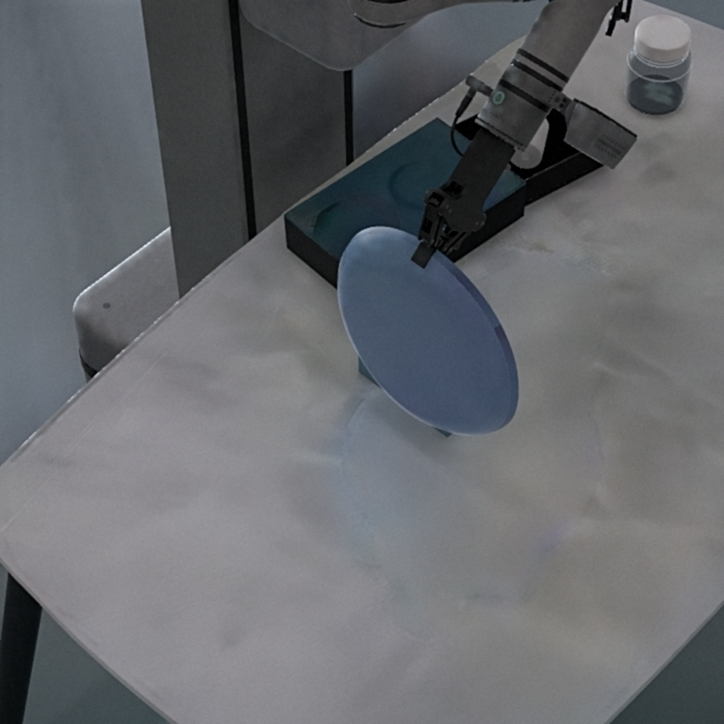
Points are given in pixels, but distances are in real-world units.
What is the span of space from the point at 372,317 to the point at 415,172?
332 millimetres

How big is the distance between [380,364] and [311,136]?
594 mm

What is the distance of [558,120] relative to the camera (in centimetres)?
227.8

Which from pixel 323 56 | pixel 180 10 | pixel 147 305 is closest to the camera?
pixel 323 56

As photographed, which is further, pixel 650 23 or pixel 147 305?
pixel 147 305

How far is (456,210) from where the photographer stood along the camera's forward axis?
174.0cm

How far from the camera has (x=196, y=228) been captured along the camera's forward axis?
2.485m

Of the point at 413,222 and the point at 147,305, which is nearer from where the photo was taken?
the point at 413,222

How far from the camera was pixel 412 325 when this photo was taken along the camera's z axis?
1814 millimetres

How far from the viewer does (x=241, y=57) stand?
2.201 m

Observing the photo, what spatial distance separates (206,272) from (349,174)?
0.456 meters

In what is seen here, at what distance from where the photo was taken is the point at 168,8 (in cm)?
220.9

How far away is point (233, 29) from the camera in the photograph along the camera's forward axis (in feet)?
7.084

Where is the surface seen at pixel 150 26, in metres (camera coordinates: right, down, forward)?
(-0.263, -0.416, 2.261)

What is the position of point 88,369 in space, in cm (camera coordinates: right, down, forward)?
(-42.1, 1.1, 279.5)

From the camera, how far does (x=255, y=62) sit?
87.77 inches

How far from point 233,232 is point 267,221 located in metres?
0.048
